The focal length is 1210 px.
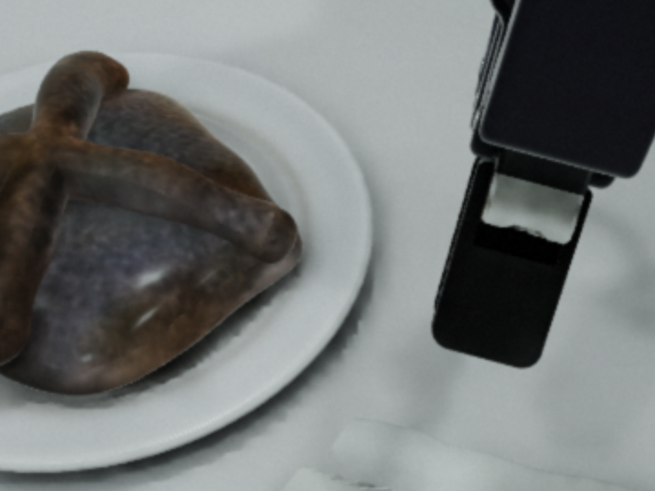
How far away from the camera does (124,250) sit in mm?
375

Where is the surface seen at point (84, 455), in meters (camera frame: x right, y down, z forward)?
(-0.070, 0.061, 0.348)

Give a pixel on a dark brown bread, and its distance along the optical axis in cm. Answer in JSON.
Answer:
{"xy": [122, 244], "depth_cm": 37.6}

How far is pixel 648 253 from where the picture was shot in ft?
1.329

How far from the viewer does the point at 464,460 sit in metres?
0.350

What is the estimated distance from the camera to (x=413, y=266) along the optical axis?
1.334 feet

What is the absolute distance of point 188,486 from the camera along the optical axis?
352mm

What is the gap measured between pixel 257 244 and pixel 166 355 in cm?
4.5

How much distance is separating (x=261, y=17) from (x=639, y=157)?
1.078 feet

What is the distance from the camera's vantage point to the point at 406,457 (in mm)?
352

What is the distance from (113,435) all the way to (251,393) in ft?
0.139

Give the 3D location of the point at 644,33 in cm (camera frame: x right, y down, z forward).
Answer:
(4.7, -3.1, 18.0)

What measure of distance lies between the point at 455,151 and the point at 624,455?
0.140 metres

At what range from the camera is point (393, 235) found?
0.417 m

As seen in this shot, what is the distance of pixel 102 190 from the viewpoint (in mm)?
381
